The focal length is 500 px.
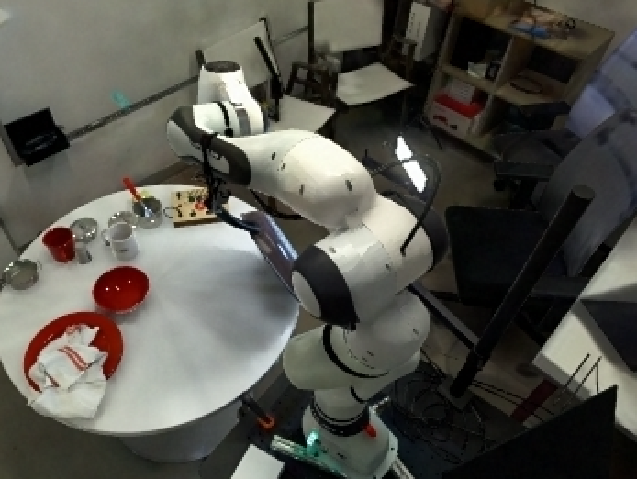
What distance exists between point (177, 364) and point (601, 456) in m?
0.980

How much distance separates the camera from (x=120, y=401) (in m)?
1.238

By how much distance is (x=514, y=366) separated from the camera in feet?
7.431

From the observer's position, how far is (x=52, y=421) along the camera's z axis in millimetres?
1888

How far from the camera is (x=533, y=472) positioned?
95.6 cm

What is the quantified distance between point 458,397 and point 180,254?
913mm

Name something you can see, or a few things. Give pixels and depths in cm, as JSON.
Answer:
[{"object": "armchair", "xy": [357, 94], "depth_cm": 292.0}]

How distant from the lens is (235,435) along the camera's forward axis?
46.84 inches

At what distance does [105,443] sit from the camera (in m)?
1.856

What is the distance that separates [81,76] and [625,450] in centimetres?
268.8

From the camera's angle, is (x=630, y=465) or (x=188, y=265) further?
(x=630, y=465)

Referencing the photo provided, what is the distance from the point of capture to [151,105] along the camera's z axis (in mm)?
2485

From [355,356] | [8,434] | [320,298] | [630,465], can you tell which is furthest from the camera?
[630,465]

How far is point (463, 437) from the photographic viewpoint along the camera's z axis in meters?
1.256

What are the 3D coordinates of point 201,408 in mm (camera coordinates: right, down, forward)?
(-308, 434, 1249)

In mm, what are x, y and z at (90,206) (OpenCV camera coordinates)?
(-812, -115, 1686)

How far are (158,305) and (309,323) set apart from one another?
983 millimetres

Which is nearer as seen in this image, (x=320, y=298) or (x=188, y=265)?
(x=320, y=298)
